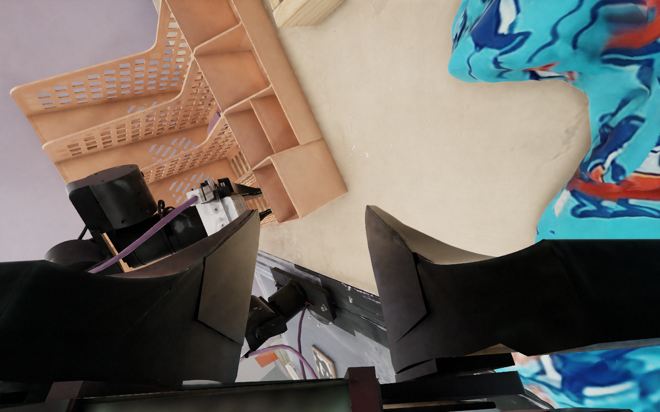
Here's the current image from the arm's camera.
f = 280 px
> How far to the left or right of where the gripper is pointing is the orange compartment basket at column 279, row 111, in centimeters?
Left: 4.8 centimeters
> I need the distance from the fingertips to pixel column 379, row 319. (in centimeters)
38.9 centimeters
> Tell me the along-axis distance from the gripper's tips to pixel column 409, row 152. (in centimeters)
12.7 centimeters
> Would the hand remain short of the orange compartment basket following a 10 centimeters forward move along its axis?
Yes
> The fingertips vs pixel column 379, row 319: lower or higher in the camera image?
Higher
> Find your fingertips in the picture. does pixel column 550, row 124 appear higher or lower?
Higher
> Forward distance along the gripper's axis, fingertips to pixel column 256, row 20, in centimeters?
30.7 centimeters
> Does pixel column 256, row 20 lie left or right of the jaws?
Left
